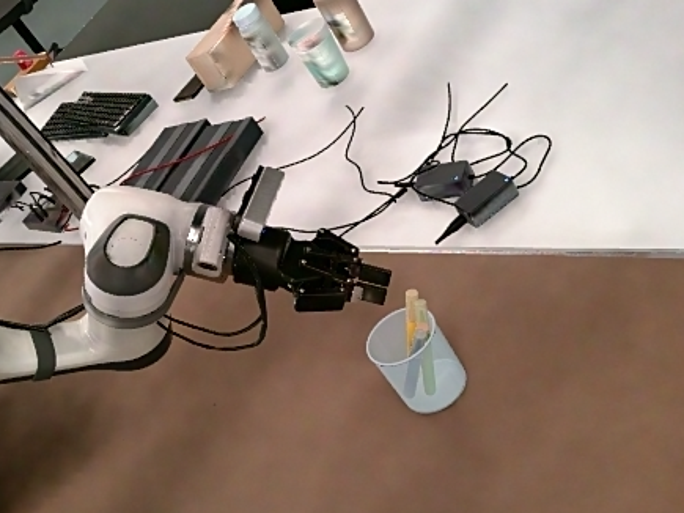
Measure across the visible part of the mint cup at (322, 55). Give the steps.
Real span ≈ 13.2 cm
Edge pixels: (302, 24), (341, 82)
Span in the image = √((341 - 302)² + (82 - 24)²) = 70 px
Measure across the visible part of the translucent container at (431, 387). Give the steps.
Real span ≈ 12.9 cm
Edge pixels: (385, 316), (452, 401)
Span in the image = √((452 - 385)² + (401 - 316)²) = 108 px
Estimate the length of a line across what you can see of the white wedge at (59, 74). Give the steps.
Real span ≈ 20.5 cm
Edge pixels: (19, 95), (84, 62)
Span in the image = √((84 - 19)² + (95 - 62)²) = 73 px
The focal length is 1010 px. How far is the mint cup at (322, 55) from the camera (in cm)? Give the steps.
Depth = focal length × real span / span in the image = 1010 × 13.2 / 70 = 190.5 cm
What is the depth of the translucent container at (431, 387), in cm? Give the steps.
Depth = focal length × real span / span in the image = 1010 × 12.9 / 108 = 120.6 cm
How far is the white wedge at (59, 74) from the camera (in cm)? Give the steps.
Depth = focal length × real span / span in the image = 1010 × 20.5 / 73 = 283.6 cm
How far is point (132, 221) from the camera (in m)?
1.136
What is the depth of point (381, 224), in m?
1.537
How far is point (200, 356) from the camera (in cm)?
153.5
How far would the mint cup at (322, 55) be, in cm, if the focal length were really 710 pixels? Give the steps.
Depth = focal length × real span / span in the image = 710 × 13.2 / 70 = 133.9 cm
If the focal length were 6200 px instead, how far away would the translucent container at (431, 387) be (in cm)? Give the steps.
Depth = focal length × real span / span in the image = 6200 × 12.9 / 108 = 740.6 cm
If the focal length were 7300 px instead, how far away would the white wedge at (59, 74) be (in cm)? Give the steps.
Depth = focal length × real span / span in the image = 7300 × 20.5 / 73 = 2050.0 cm
